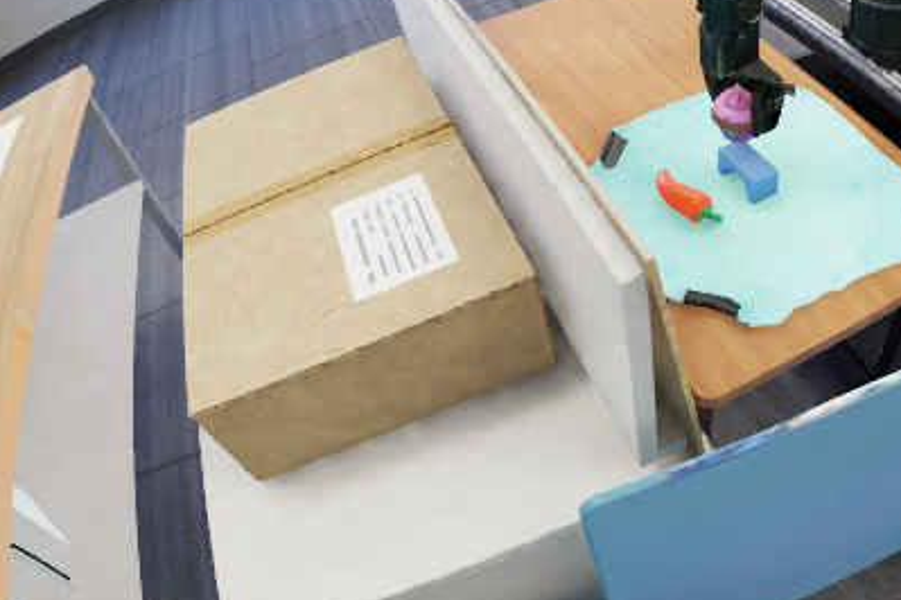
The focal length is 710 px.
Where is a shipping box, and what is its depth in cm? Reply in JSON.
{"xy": [335, 262], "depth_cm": 65.9}
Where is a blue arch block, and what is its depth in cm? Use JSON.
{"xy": [748, 168], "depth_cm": 62.3}
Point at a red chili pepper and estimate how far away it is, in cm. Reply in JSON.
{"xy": [685, 195], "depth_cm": 61.9}
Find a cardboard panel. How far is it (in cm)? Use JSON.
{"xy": [676, 368], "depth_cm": 48.9}
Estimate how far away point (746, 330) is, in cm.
54.5
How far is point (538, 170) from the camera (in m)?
0.519
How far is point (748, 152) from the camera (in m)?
0.637
